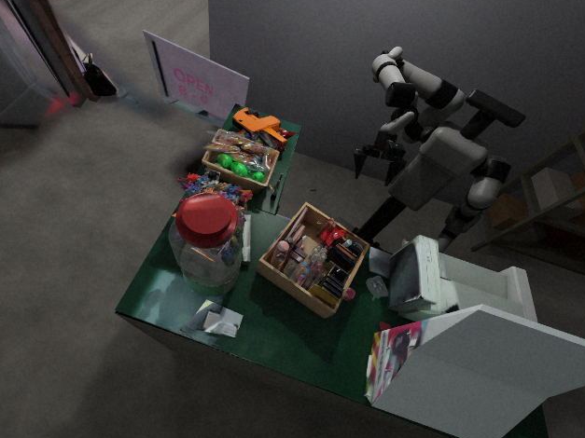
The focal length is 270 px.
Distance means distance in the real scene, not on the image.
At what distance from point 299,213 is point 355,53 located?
4.883 feet

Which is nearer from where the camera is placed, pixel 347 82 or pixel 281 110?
pixel 347 82

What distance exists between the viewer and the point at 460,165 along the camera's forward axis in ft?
3.526

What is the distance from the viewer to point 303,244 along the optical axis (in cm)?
95.5

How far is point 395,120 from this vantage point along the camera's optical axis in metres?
0.783

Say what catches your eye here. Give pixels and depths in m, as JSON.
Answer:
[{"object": "orange price label gun", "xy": [251, 122], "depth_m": 1.107}, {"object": "clear lollipop jar", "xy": [218, 257], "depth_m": 0.568}, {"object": "white slip", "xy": [213, 318], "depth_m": 0.770}]

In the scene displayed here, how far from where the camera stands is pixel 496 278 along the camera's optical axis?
896 mm

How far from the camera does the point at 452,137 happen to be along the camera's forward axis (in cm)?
104.4

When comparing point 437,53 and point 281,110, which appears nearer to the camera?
point 437,53

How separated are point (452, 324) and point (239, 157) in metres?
0.774

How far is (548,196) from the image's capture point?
6.891 ft

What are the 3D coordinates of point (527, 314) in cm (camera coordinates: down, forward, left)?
(26.1, 81.8, -63.5)

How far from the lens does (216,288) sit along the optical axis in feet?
2.403

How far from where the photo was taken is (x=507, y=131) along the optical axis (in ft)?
6.891

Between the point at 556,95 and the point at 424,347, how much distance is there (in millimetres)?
2087

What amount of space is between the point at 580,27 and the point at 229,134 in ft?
6.370

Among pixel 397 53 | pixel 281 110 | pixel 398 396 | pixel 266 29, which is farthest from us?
pixel 281 110

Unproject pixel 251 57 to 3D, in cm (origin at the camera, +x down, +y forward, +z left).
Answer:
(-121.9, 202.8, 32.4)
